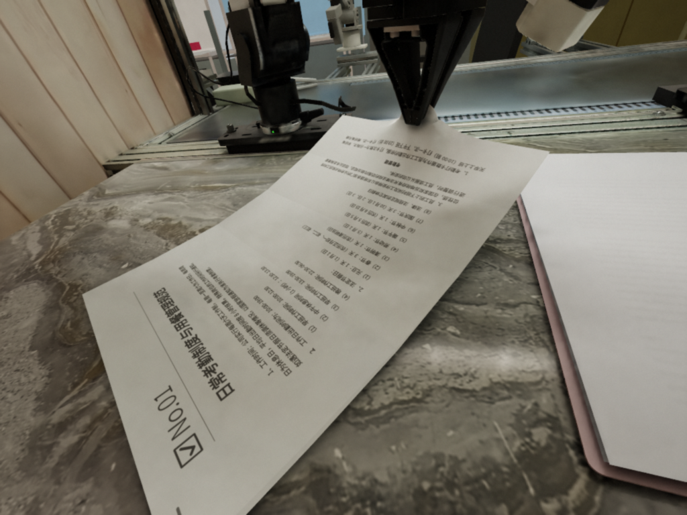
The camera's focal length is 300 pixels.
Answer this for the image: the pink folder at (591, 455) closer to the camera than the printed paper sheet at (280, 316)? yes
Answer this for the image: the spot at pixel (181, 161) closer to the camera than the spot at pixel (390, 210)? no
Answer this for the image: the spot at pixel (266, 424) closer to the camera than the spot at pixel (415, 304)? yes
Answer this for the image: the spot at pixel (121, 333) closer to the camera than the spot at pixel (49, 138)? yes
Tell me the distance from the camera to the spot at pixel (190, 334). approximately 18.9 cm
how far the spot at pixel (190, 334) from the pink folder at (591, 455) approximately 20.7 cm
How distant is the printed paper sheet at (280, 316) from the spot at pixel (121, 333)? approximately 10.6 cm
